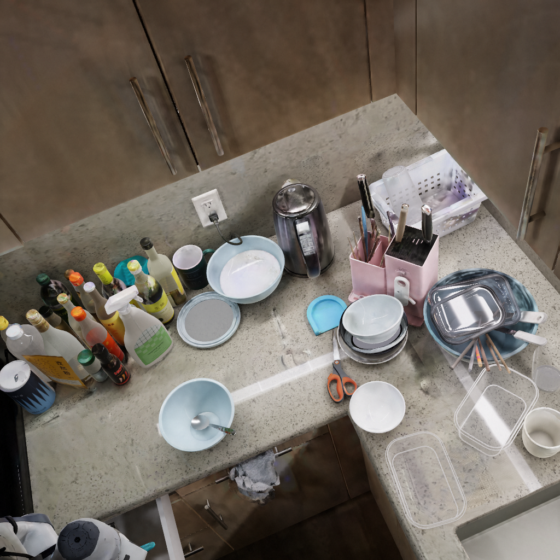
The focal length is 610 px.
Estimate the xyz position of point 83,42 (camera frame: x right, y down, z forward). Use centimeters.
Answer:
(-29.7, -36.0, 92.5)

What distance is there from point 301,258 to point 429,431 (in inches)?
21.94

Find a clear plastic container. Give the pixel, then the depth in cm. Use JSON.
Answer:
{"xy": [410, 458], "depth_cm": 137.8}

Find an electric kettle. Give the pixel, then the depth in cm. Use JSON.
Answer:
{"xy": [312, 239], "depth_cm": 153.5}

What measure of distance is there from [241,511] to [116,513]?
1.589 feet

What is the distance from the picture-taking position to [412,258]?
141.8 cm

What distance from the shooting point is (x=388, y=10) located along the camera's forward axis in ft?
3.525

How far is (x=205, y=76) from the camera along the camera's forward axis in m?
1.041

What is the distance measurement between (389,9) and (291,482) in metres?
1.292

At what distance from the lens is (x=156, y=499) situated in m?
1.484

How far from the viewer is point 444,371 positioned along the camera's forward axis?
1488mm

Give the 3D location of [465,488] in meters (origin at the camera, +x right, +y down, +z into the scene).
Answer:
(0.402, 0.451, 1.322)

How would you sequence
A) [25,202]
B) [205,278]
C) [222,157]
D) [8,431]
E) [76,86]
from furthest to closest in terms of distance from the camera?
1. [205,278]
2. [8,431]
3. [222,157]
4. [25,202]
5. [76,86]

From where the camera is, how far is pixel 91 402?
1.612 m

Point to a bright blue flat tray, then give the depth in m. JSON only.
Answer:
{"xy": [330, 309], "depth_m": 1.647}

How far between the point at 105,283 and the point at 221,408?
1.430ft

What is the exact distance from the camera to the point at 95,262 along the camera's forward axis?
1661 mm

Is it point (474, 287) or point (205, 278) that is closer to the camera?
point (474, 287)

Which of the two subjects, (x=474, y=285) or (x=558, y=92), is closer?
(x=558, y=92)

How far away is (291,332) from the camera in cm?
163.0
